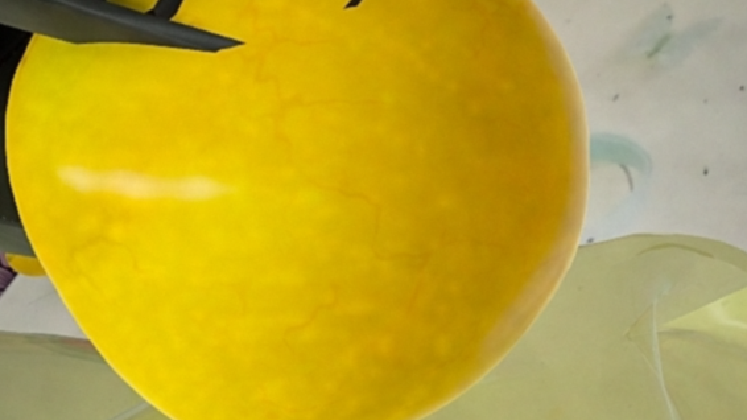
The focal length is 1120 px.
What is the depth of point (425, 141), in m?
0.112
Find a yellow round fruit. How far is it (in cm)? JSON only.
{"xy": [421, 156], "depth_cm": 11.2}
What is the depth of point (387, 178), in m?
0.110
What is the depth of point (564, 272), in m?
0.139
